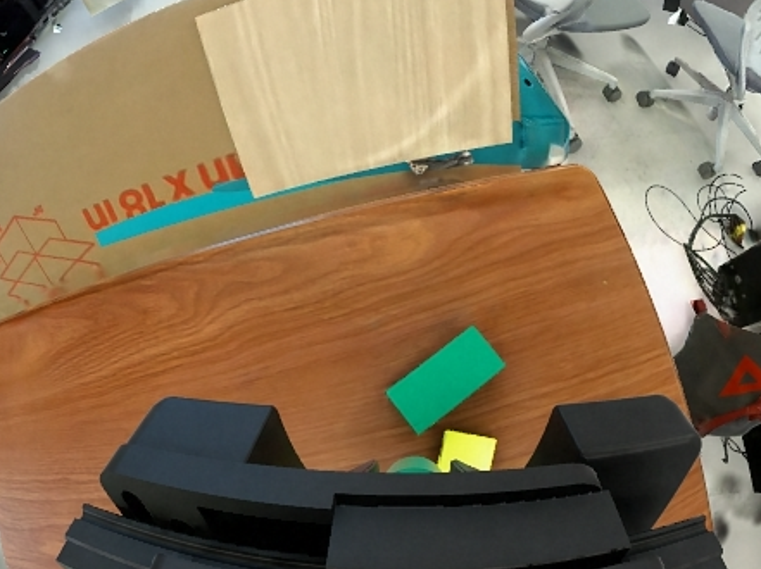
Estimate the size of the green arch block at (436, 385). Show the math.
True size ≈ 5.9 cm
Edge pixels: (401, 413), (490, 346)
Size in pixels = √((490 - 401)² + (413 - 346)²) = 111 px
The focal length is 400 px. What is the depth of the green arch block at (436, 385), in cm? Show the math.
Depth = focal length × true size / size in pixels = 400 × 5.9 / 111 = 21.3 cm
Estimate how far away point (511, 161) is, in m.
0.32
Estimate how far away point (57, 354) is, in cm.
23.9
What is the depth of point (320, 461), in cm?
22.0
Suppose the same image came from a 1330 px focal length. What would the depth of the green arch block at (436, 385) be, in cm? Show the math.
Depth = focal length × true size / size in pixels = 1330 × 5.9 / 111 = 70.7 cm
